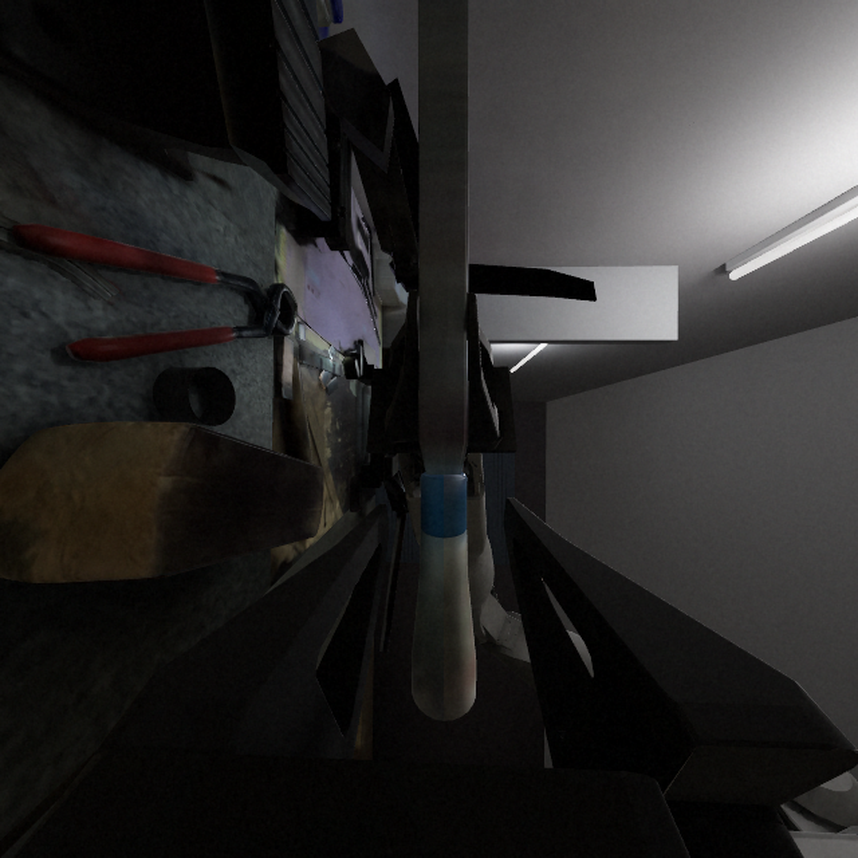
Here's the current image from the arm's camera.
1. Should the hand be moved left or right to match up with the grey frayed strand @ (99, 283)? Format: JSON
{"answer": "left"}
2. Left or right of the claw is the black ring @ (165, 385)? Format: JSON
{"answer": "left"}
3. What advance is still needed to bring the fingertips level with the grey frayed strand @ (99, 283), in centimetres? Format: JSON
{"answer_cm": 7.5}
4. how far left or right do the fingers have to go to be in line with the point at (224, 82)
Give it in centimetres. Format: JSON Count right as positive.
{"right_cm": -10.3}
